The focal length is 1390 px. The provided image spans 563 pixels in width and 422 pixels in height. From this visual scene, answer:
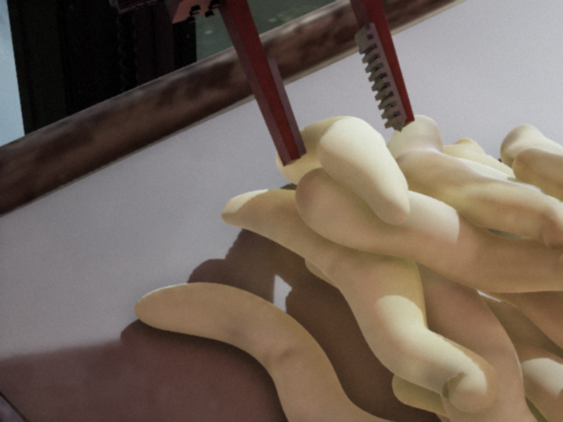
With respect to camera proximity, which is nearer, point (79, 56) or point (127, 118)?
point (127, 118)

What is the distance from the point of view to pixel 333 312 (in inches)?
22.14

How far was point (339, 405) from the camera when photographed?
0.50 metres

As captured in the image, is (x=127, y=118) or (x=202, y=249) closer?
(x=202, y=249)

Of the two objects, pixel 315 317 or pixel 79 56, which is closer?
pixel 315 317

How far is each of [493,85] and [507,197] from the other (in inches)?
8.30

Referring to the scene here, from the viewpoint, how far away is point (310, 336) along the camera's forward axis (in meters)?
0.53

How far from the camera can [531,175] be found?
1.766ft

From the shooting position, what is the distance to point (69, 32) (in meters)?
1.09

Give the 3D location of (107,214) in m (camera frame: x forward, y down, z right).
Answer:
(0.609, 0.001, -0.076)

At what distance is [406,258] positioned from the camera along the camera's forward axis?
0.50 m

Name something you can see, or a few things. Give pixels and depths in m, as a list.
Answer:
- curved pale yellow strip (368, 288): 0.493 m

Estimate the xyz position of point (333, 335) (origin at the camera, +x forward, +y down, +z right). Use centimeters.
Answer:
(55.2, 5.0, 2.1)

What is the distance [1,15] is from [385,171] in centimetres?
156.2

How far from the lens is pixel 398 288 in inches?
19.39

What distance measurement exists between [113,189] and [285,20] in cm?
174.0

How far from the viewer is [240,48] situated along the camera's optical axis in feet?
1.79

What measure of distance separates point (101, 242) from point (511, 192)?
191mm
